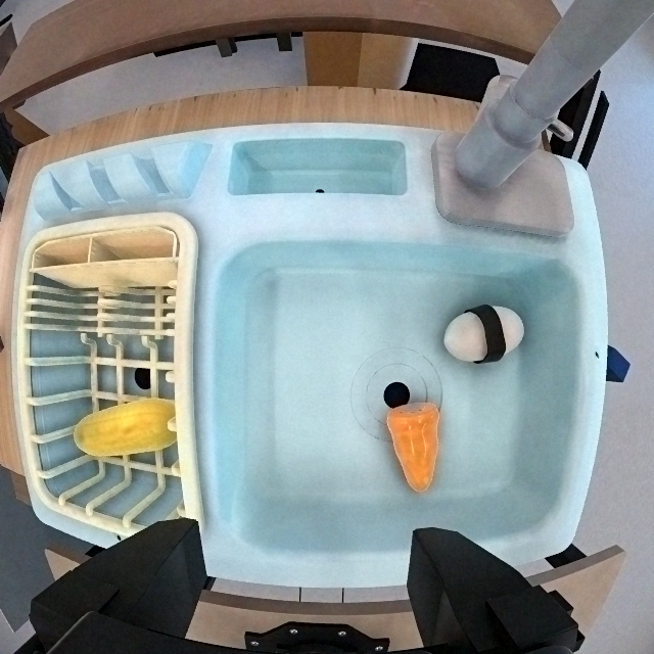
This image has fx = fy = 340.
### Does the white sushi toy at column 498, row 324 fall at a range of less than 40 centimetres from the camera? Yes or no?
Yes

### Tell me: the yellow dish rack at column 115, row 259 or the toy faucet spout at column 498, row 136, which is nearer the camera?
The toy faucet spout

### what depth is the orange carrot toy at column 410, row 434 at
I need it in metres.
Around 0.183 metres

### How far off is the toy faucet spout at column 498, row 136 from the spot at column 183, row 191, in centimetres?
Around 14.9 centimetres

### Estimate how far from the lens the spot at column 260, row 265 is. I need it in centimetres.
Around 19.4 centimetres

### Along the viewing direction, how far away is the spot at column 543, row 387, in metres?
Around 0.187 metres

